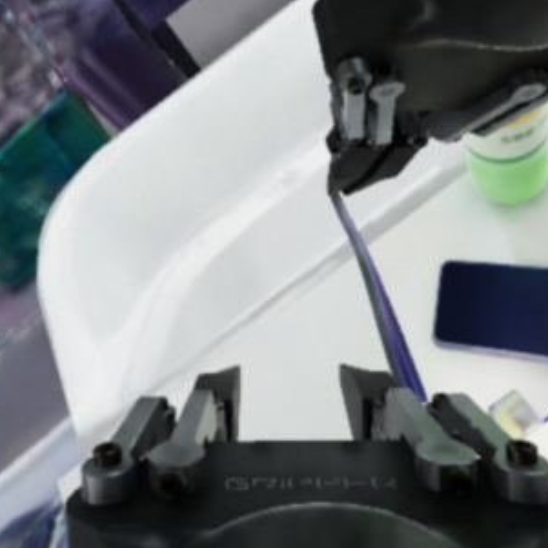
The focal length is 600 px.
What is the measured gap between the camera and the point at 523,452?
0.379 ft

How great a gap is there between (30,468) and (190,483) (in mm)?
928

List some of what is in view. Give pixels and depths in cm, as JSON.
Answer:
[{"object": "long thin dark strip", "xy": [395, 343], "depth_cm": 25.6}]

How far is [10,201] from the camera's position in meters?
1.548

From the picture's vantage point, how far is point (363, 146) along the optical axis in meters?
0.236

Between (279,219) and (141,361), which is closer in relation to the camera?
(141,361)

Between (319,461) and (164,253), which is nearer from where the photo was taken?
(319,461)

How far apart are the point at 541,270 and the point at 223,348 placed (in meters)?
0.312

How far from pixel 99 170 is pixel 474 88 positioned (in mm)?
682

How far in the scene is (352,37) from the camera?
0.171m

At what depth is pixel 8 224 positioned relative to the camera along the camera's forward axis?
1.603m

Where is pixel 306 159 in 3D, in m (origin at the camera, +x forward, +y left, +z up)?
(0.926, -0.050, 0.180)

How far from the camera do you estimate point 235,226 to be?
37.05 inches

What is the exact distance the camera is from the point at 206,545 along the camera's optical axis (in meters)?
0.094

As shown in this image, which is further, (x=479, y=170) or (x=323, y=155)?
(x=323, y=155)

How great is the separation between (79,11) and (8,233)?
2.089 feet

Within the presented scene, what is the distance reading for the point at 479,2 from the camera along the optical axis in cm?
15.1

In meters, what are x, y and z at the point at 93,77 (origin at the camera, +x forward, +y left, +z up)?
(1.431, 0.452, 0.491)
